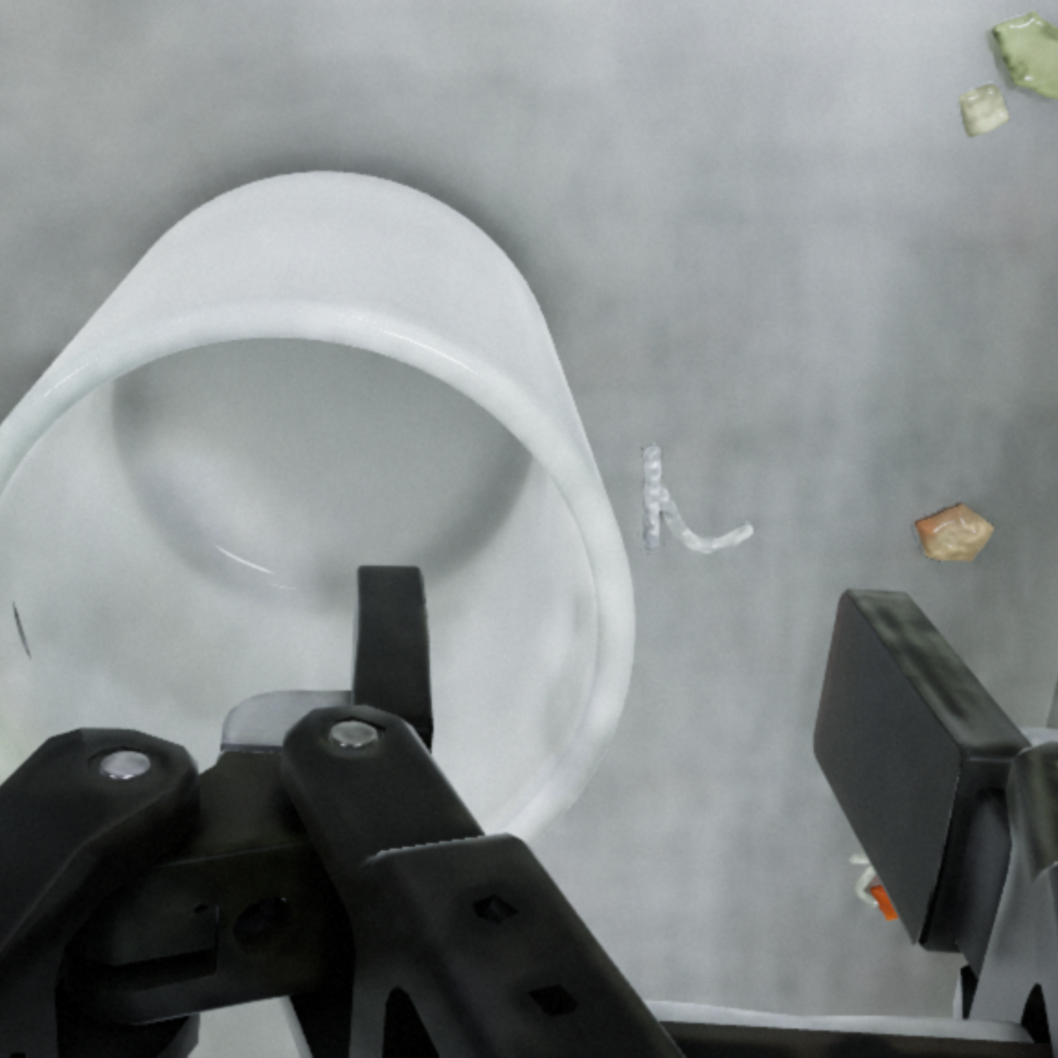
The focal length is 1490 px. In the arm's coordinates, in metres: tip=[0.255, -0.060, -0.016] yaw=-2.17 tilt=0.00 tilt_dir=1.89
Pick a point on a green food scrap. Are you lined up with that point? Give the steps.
Green food scrap: pixel (1042, 67)
Spot straight below the gripper: (612, 630)
Gap right in the image ≈ 0.077 m
Gap up in the image ≈ 0.059 m
Image right, in the arm's axes = (cos(yaw), sin(yaw)) = (cos(-2.17), sin(-2.17)) = (-0.564, -0.826)
Image up, in the arm's axes = (-sin(yaw), cos(yaw)) = (0.826, -0.564)
Move = gap right × image right + gap up × image up = 0.077 × (-0.564, -0.826) + 0.059 × (0.826, -0.564) = (0.005, -0.097) m
New position = tip + move = (0.255, -0.060) + (0.005, -0.097) = (0.260, -0.157) m
Distance to move = √(0.005² + (-0.097)²) = 0.097 m
Lined up (within 0.02 m)? 0.097 ≥ 0.02, so no
